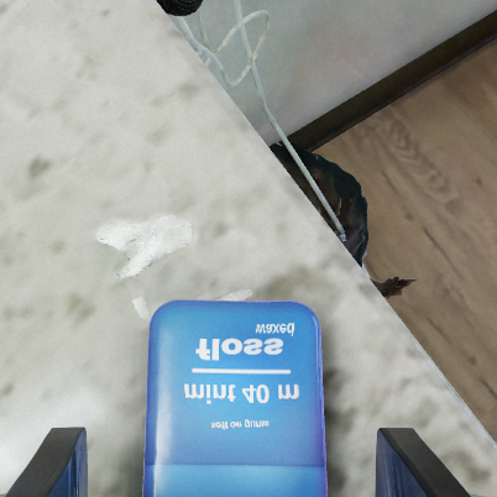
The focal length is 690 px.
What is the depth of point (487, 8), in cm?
108.8
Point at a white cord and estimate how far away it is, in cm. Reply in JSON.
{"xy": [200, 47], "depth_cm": 46.8}
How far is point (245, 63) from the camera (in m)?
0.78
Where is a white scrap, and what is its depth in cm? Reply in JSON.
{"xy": [139, 241], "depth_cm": 17.8}
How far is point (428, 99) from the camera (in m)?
1.17
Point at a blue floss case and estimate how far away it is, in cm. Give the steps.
Pixel: (235, 414)
Endpoints: (146, 416), (323, 416)
Size in pixels = 323 - 146 = 177 px
Physical size: about 3.9 cm
Distance = focal length * physical size / size in pixels = 690 * 3.9 / 177 = 15.2 cm
